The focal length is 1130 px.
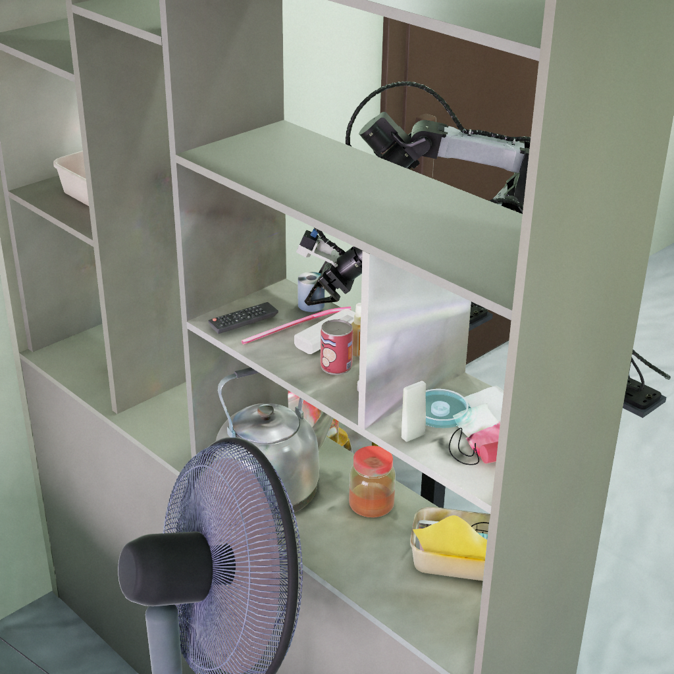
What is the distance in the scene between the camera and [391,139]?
242.2cm

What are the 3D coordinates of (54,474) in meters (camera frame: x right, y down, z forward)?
(-0.786, 0.382, 3.140)

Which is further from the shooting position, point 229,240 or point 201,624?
point 229,240

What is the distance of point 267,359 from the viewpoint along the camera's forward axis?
225.0 centimetres

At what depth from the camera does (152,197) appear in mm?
2589

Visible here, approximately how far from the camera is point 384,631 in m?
2.20

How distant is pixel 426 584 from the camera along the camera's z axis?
7.491 feet

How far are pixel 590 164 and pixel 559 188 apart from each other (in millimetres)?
72

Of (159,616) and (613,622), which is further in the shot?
(613,622)

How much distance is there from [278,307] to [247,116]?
0.41 metres

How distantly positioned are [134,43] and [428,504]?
1.18 meters

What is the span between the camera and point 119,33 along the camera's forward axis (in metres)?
2.36

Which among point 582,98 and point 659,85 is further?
point 659,85

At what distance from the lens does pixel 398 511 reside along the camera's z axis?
2474 millimetres

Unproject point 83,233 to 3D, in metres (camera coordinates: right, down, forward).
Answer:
(-0.579, -0.235, 2.571)

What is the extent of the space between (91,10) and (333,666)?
56.40 inches

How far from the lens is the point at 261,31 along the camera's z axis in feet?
7.26

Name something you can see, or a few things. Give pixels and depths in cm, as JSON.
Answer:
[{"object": "jar", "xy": [376, 496], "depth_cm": 242.3}, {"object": "red drink can", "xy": [341, 347], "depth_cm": 217.3}, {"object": "white slab", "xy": [418, 404], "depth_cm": 199.7}, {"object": "black fan", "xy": [151, 580], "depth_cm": 198.7}, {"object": "translucent teal lid", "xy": [439, 403], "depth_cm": 210.9}]
